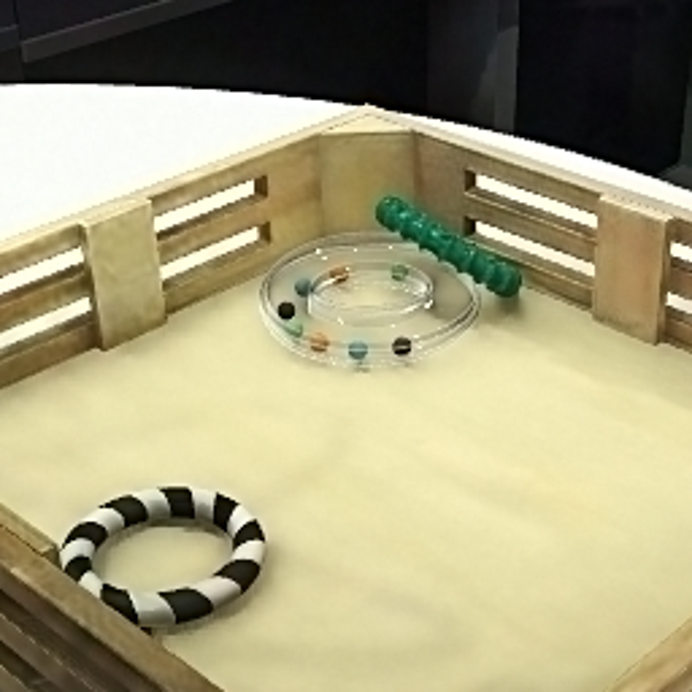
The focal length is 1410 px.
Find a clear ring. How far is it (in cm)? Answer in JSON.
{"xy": [374, 341], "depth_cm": 50.1}
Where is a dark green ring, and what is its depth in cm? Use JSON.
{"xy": [485, 266], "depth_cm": 52.2}
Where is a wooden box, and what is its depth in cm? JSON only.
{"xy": [590, 587], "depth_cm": 40.7}
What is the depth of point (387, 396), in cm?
49.8
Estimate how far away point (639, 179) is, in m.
0.661
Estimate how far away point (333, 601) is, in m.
0.404
